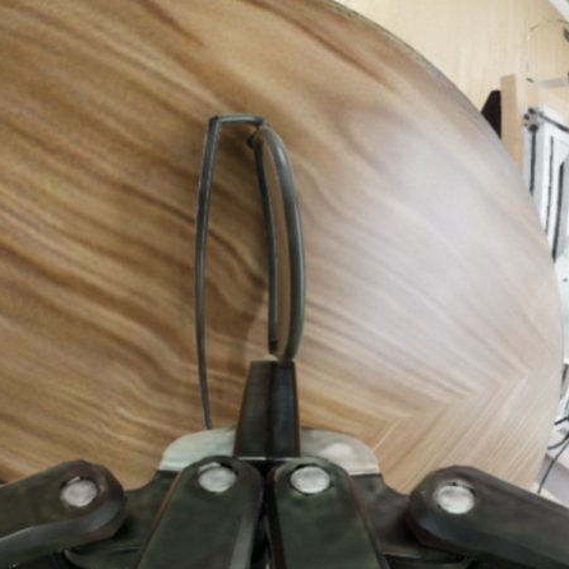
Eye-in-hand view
Estimate how much forward motion is left before the fingertips draw level with the sunglasses at (280, 237). Give it in cm. 2
From the wrist camera view, is the spot at (482, 360) on the gripper's left side? (Y/N) N
What is the forward (approach-axis) distance from the jaw tips to the spot at (482, 360) in cm? 6
In which direction and by how much should the end effector translate sideways to align with the spot at (83, 415) in cm? left 6
For this frame, decide whether the end effector is aligned with the sunglasses at (280, 237) to within 2.2 cm. (Y/N) N
